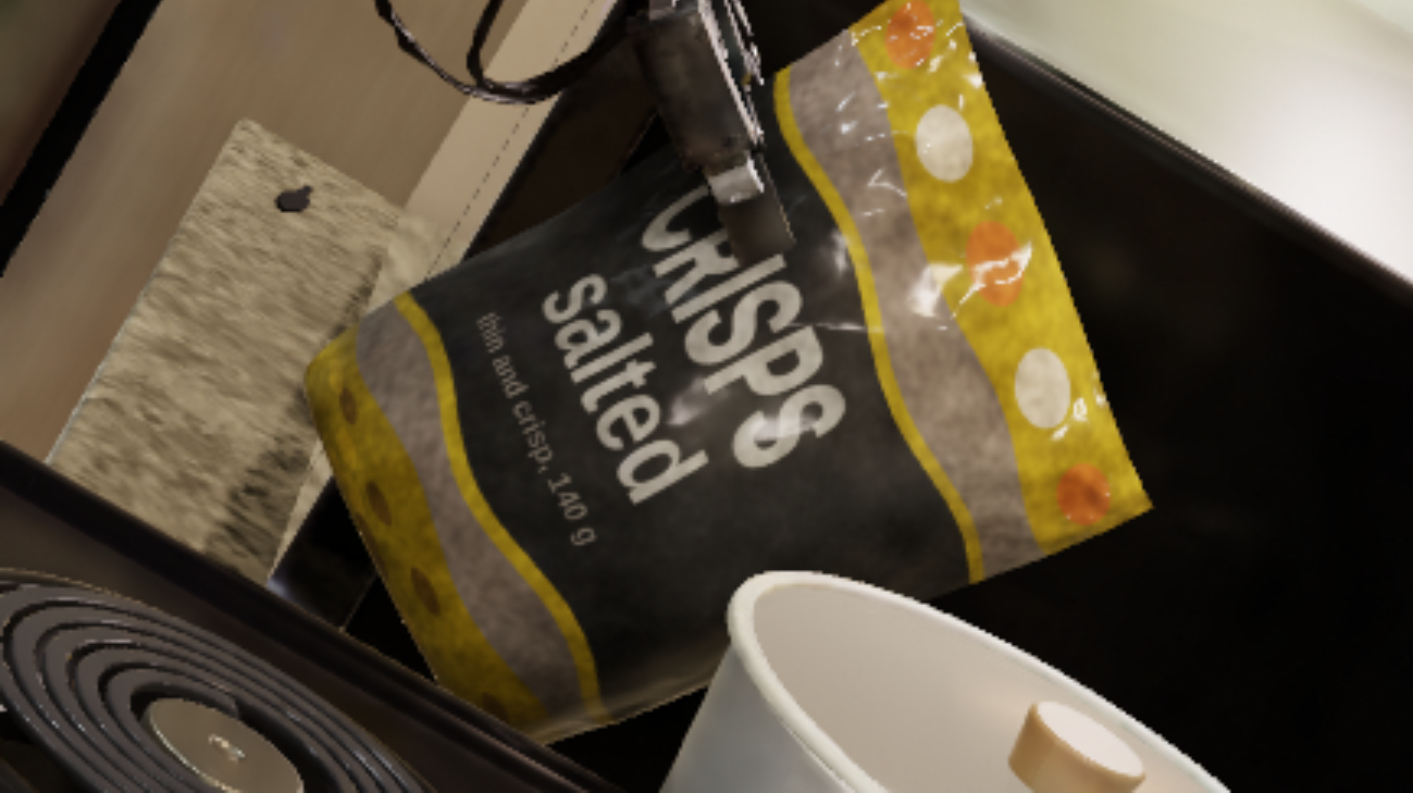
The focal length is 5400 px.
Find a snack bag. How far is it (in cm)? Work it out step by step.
Position in the image: (624, 484)
Edge pixels: (346, 503), (1046, 231)
Size in pixels = √((1046 − 346)² + (503 − 231)²) = 751 px
Physical size ≈ 26.9 cm
Depth = focal length × physical size / size in pixels = 5400 × 26.9 / 751 = 193.4 cm
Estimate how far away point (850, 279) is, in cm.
191.4
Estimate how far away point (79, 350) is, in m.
2.740
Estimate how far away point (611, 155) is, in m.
2.022
